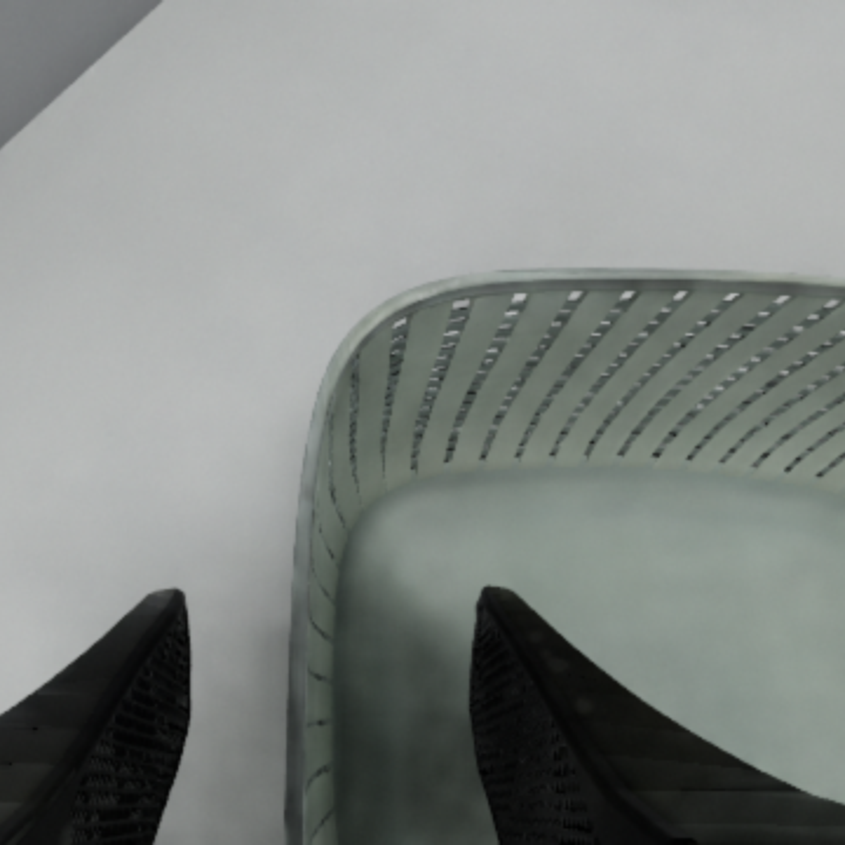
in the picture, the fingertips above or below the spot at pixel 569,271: below
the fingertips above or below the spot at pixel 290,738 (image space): above
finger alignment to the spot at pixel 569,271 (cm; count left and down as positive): [-4, -6]
